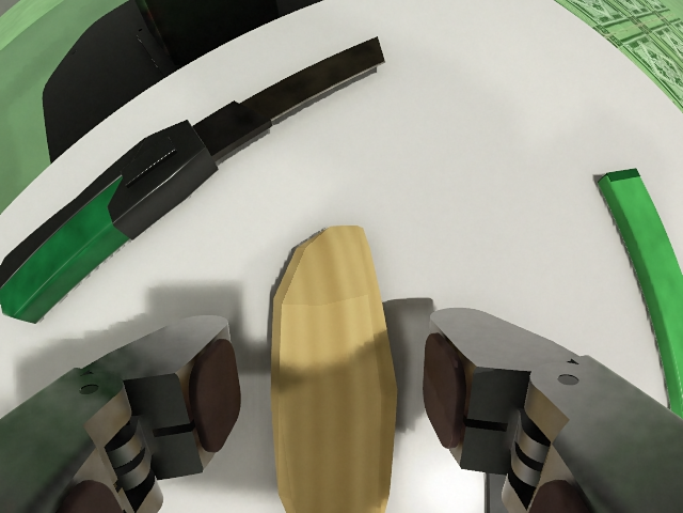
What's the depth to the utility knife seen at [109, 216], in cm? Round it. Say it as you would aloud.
Fourteen centimetres.
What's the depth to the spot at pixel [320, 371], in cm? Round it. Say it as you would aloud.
Eleven centimetres.
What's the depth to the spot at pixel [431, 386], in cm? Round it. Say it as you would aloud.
Ten centimetres.
